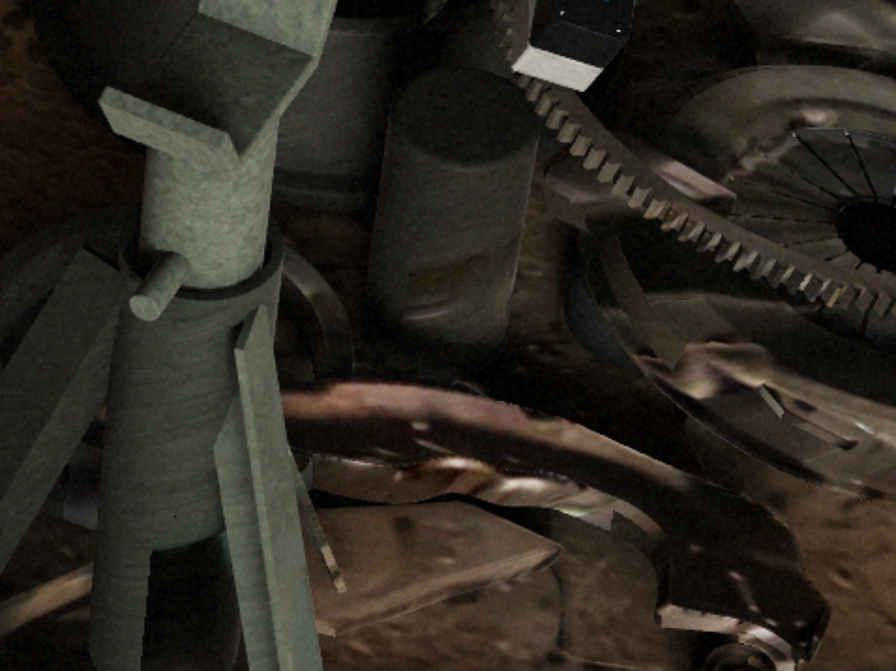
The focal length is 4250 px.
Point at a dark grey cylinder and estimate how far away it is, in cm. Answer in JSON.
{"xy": [456, 207], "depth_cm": 156.0}
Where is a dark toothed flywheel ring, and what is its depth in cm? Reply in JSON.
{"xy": [668, 203], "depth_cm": 154.8}
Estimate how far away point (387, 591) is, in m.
1.526
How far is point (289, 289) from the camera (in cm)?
161.3
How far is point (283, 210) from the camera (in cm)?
167.9
